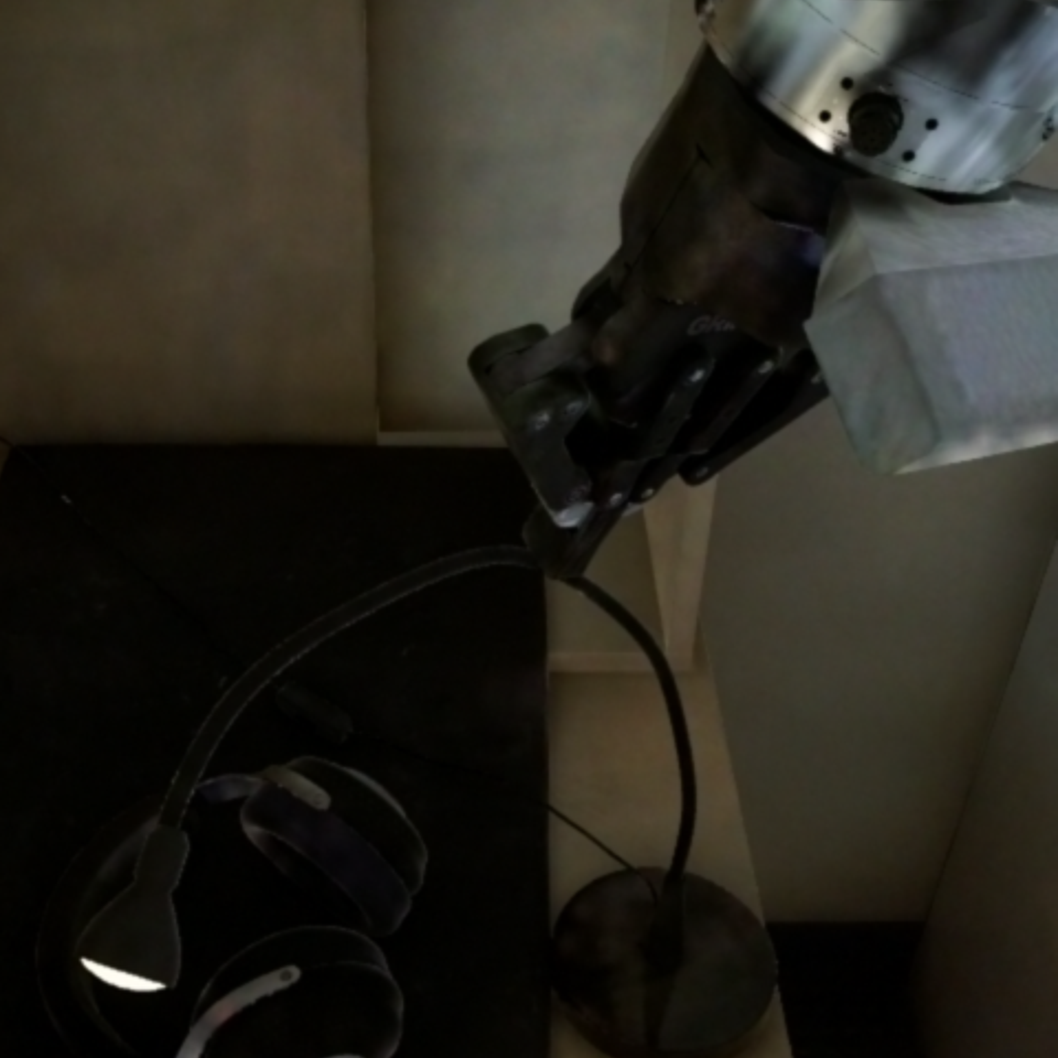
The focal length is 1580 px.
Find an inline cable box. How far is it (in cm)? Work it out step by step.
Pixel: (300, 708)
Edges: (279, 692), (345, 733)
Size in pixels = sqrt((345 - 279)**2 + (733 - 692)**2) = 78 px
Actual size ~ 5.0 cm
Distance from the camera = focal length * actual size / size in pixels = 1580 * 5.0 / 78 = 101.3 cm
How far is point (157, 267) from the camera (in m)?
1.112
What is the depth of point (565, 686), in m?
1.032
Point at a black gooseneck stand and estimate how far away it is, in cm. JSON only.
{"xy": [697, 1017], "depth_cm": 82.1}
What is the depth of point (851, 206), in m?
0.340
